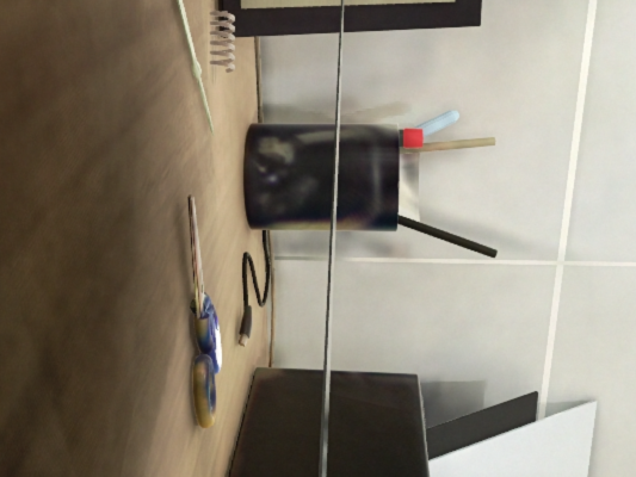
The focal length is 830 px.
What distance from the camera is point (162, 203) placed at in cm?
37.5

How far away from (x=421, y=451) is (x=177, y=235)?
0.266m

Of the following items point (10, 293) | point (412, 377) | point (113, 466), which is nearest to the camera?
point (10, 293)

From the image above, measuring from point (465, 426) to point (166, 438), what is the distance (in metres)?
0.409

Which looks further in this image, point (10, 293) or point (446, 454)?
point (446, 454)

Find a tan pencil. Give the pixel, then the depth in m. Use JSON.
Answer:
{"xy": [471, 143], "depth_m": 0.656}

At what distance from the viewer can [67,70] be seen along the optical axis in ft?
0.833

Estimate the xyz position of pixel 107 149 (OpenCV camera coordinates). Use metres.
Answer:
(-0.074, -0.031, 0.294)

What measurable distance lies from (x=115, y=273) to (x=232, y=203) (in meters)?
0.266

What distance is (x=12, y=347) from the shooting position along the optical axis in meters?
0.216

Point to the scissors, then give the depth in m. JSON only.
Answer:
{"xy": [209, 341], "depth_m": 0.439}

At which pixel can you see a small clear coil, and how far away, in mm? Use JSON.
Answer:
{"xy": [232, 17], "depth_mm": 475}

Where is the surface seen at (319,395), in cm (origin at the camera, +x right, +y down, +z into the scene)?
(0.1, 12.0, 64.0)

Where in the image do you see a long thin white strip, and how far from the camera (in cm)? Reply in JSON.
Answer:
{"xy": [198, 69], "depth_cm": 43.1}

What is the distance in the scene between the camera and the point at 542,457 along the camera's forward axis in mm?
796

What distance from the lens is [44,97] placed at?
23.6 centimetres

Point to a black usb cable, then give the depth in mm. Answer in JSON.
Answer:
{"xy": [242, 333], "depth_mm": 586}

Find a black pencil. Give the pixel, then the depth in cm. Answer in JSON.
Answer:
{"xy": [491, 252], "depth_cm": 64.1}

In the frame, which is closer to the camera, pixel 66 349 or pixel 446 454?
pixel 66 349

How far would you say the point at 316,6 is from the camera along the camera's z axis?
517 millimetres

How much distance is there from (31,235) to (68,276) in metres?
0.031

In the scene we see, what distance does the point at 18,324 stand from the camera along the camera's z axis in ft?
0.721

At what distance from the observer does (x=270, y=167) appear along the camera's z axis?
60.8 centimetres
